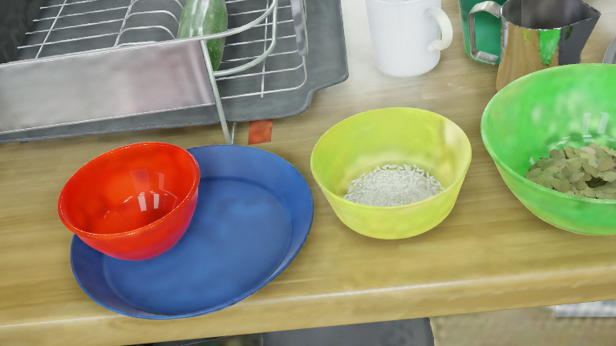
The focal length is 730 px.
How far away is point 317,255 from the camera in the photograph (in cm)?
54.1

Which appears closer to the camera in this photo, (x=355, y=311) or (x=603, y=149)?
(x=355, y=311)

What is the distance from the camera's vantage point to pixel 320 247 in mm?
548

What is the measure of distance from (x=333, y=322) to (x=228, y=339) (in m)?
0.725

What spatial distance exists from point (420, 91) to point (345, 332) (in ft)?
2.126

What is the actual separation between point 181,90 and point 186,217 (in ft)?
0.395

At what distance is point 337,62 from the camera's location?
0.706m

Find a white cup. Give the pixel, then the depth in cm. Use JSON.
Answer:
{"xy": [415, 50], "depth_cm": 68.1}

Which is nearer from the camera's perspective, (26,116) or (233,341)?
(26,116)

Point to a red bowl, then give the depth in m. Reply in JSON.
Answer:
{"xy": [158, 198], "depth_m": 0.599}

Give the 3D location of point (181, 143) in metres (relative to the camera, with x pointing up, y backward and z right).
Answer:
(0.027, -0.677, -0.117)

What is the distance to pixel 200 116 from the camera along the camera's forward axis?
655mm

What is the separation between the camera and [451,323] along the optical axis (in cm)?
106.6

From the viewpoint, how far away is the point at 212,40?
64.1cm

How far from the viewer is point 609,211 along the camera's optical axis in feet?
1.491

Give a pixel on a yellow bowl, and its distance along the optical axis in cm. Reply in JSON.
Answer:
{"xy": [431, 130], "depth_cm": 57.9}

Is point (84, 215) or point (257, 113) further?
point (257, 113)

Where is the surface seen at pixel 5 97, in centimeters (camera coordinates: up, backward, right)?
(6.2, -60.1, -24.9)

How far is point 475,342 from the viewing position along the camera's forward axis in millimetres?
1036

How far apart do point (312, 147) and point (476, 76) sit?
0.177 meters

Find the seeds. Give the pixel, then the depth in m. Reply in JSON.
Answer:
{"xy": [557, 160], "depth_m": 0.554}
